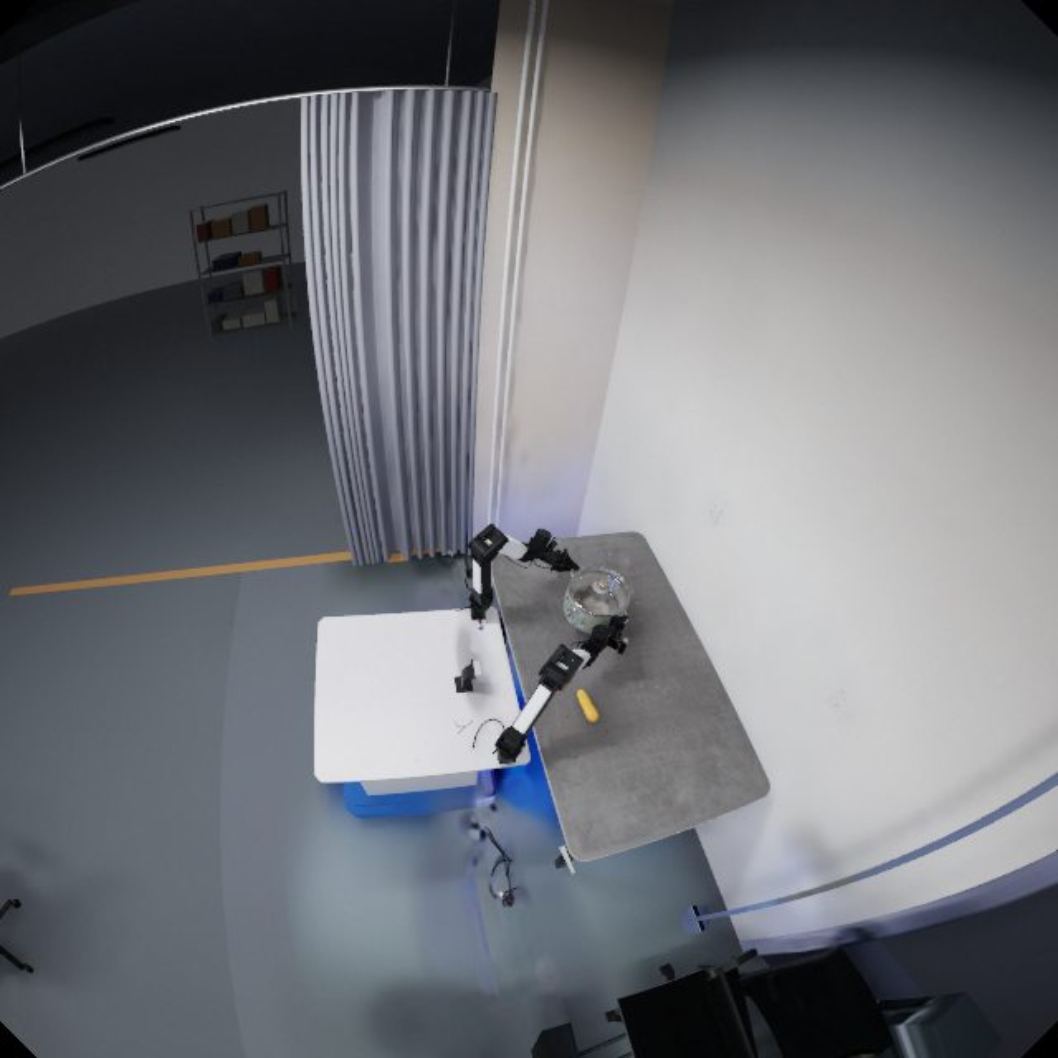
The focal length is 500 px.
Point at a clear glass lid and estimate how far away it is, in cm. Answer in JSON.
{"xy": [595, 589], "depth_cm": 182.9}
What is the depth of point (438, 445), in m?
2.577
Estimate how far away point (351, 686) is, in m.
1.622
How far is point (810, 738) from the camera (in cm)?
131.2
